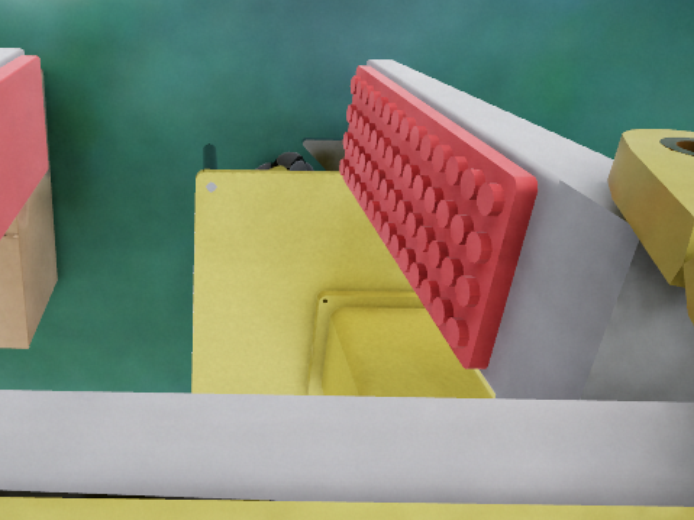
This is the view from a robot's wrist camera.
Input: What's the camera's distance to the spot at pixel 381,71?
Output: roughly 9.6 cm
Input: Can you tell how far the spot at pixel 570,391 is from the camera?
Output: roughly 5.4 cm
Input: which is nearer, the spot at pixel 92,13 or the spot at pixel 148,277
Output: the spot at pixel 92,13
Input: Camera-to-spot at pixel 174,206 range?
Output: roughly 95.7 cm
Input: please estimate depth for the spot at pixel 141,297
Output: roughly 102.9 cm
Input: How far from the camera would you say the spot at pixel 502,407 is?
Output: roughly 2.7 cm
